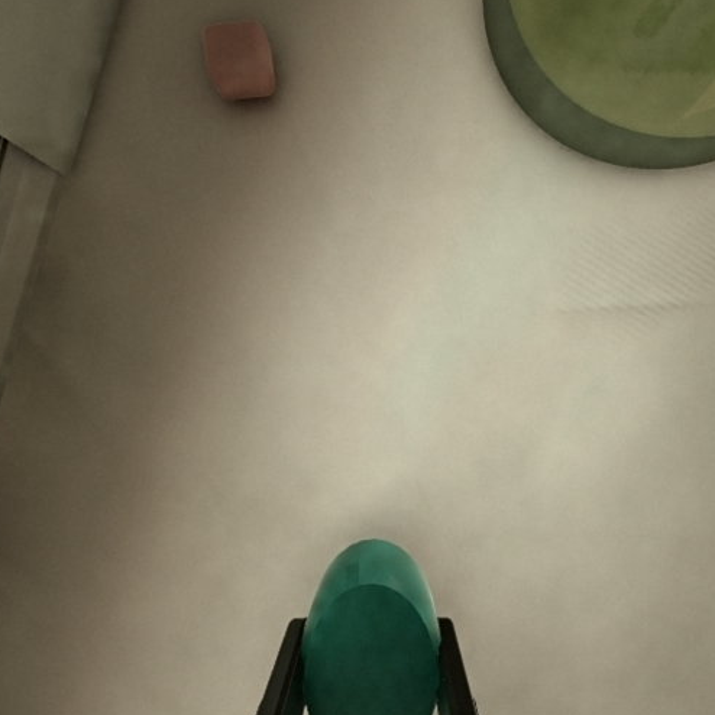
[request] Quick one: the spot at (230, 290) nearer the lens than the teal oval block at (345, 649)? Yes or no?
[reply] no
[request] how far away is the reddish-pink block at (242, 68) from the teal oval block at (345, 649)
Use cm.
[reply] 18.7 centimeters
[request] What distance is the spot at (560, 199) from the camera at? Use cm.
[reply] 11.9 centimeters
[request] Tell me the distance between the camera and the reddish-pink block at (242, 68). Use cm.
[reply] 12.2 centimeters
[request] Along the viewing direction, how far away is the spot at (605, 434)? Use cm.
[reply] 10.9 centimeters
